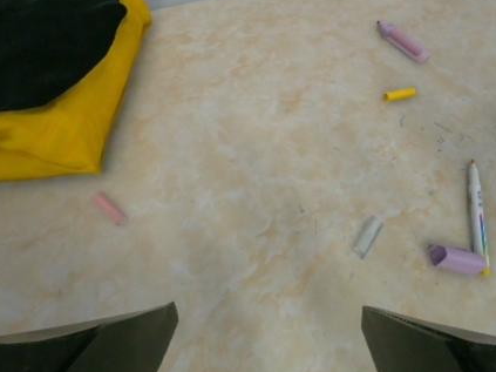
Check whether the pink marker seen at (399, 34) lies right of the TCP.
[A] No
[B] Yes
B
Check whether the white pen seen at (474, 183) lies right of the TCP.
[A] No
[B] Yes
B
Check whether the yellow cloth seen at (47, 130) lies right of the TCP.
[A] Yes
[B] No
B
